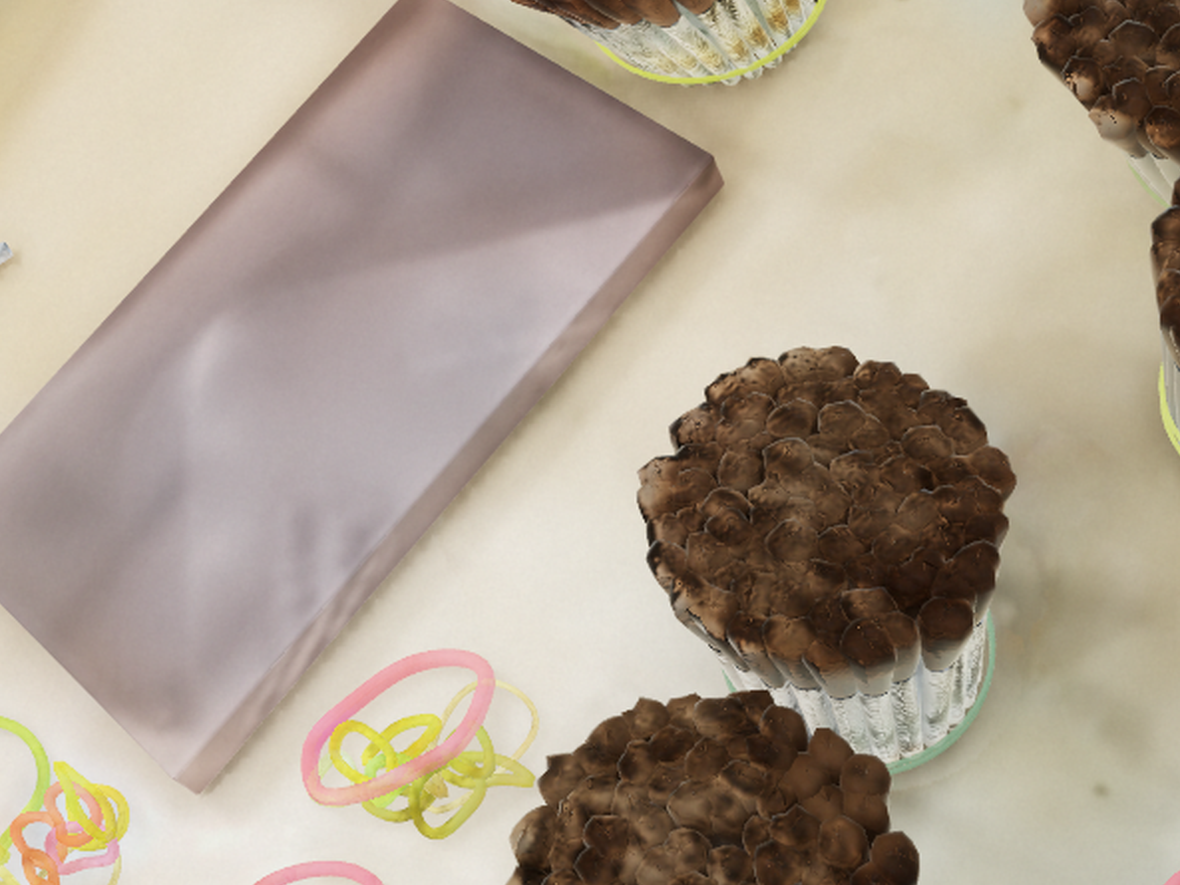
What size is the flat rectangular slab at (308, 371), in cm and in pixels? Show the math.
Actual size ~ 18.0 cm
Edge pixels: (56, 662), (569, 71)
Size in the image = sqrt((569 - 56)**2 + (662 - 71)**2) = 783 px
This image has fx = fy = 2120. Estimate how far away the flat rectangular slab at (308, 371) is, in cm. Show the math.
Depth = focal length * actual size / size in the image = 2120 * 18.0 / 783 = 48.7 cm
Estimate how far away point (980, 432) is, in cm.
37.6
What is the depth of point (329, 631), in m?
0.46
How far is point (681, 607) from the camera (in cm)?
37.5
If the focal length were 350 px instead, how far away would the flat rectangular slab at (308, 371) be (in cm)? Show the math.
Depth = focal length * actual size / size in the image = 350 * 18.0 / 783 = 8.0 cm
